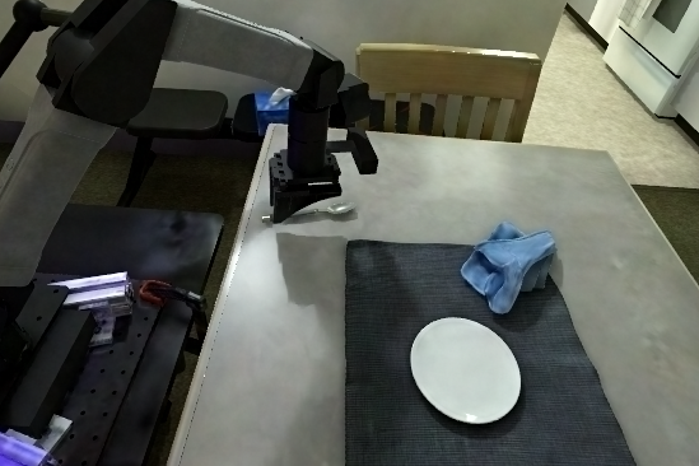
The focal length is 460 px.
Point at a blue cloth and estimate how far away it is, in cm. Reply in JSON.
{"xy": [509, 269], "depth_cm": 65.9}
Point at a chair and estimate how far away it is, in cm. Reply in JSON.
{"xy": [386, 60], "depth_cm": 102.1}
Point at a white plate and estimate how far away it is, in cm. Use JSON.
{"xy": [487, 382], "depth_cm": 57.4}
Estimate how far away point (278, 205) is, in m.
0.694
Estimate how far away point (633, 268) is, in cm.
76.0
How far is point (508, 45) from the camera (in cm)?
175.5
